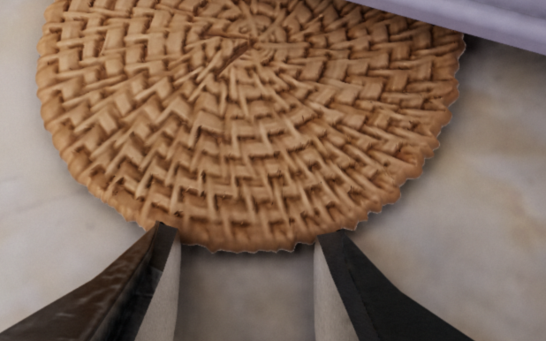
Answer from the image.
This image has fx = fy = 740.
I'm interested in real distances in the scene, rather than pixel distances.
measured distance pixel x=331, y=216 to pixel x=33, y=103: 7.4 cm.
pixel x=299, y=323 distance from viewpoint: 15.4 cm.
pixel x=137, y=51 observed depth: 16.8 cm.
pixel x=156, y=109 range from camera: 16.3 cm.
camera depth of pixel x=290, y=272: 15.8 cm.
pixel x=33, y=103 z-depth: 17.0 cm.
